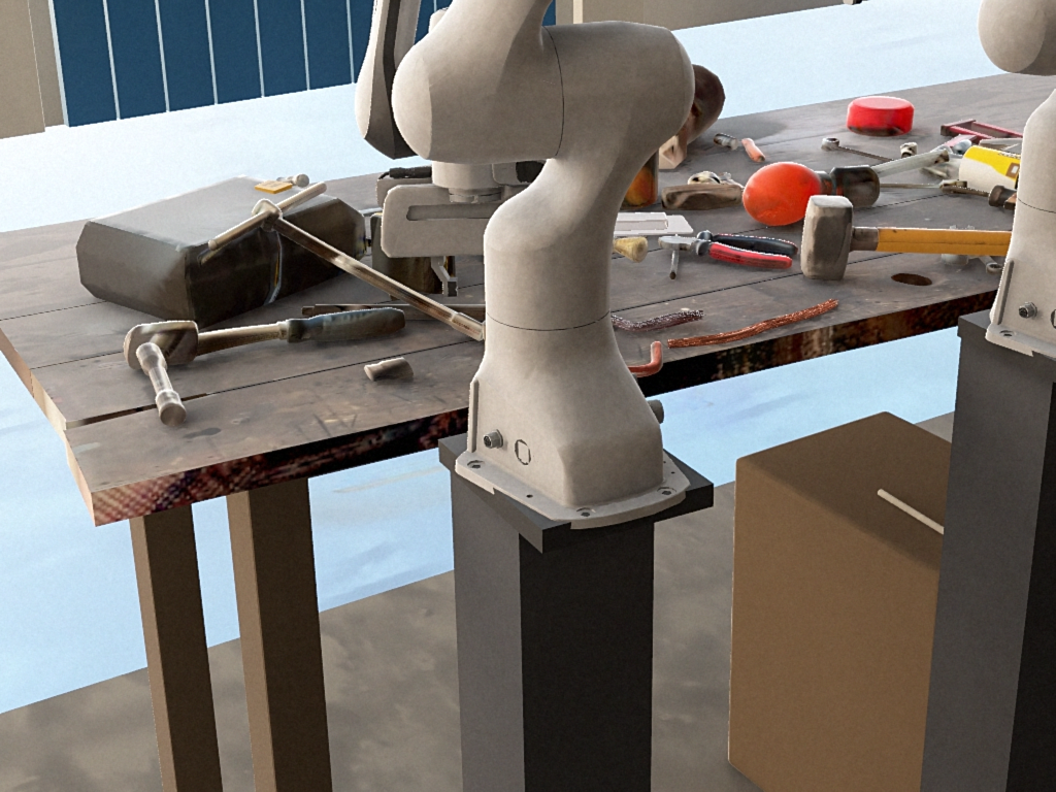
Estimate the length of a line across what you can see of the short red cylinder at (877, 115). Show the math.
True size ~ 9.7 cm
Opposite edges: (847, 113), (912, 119)
Apparent size = sqrt((912 - 847)**2 + (119 - 113)**2) = 65 px
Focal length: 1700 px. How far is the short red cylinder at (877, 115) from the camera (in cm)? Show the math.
Distance from the camera = focal length * true size / apparent size = 1700 * 9.7 / 65 = 253.7 cm
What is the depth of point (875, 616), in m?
2.302
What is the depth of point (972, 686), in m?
1.972
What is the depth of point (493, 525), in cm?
154.1
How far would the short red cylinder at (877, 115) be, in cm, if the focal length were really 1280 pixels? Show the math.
Distance from the camera = focal length * true size / apparent size = 1280 * 9.7 / 65 = 191.0 cm
